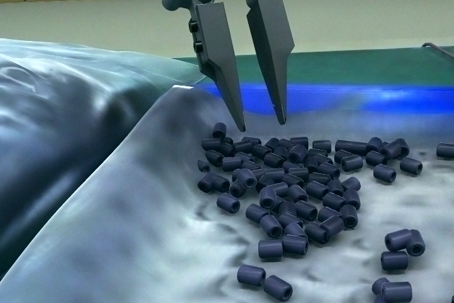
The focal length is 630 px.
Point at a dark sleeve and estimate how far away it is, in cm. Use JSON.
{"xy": [276, 290], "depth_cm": 25.6}
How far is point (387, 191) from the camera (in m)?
0.334
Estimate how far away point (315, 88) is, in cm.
39.3
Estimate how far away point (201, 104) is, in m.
0.393
